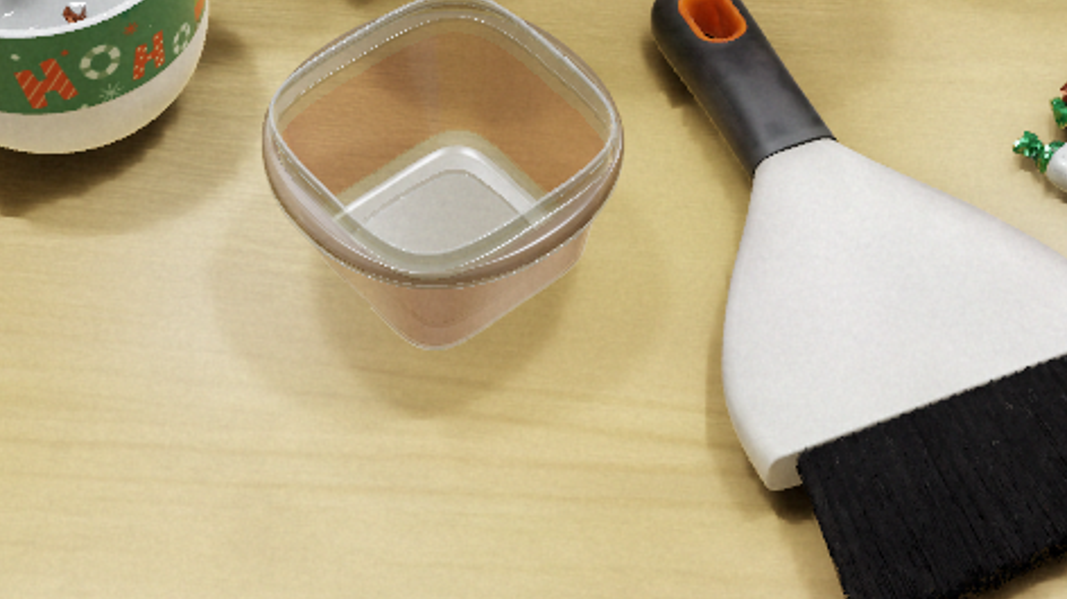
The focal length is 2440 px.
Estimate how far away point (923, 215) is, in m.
0.904
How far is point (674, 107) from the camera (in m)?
0.969
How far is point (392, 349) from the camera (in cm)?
89.1
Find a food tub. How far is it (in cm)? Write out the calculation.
Pixel: (408, 159)
Edges: (336, 38), (564, 275)
Size in pixels = √((564 - 336)² + (275 - 38)²) = 329 px
Actual size ≈ 12.0 cm
Distance from the camera = focal length × actual size / size in pixels = 2440 × 12.0 / 329 = 89.0 cm
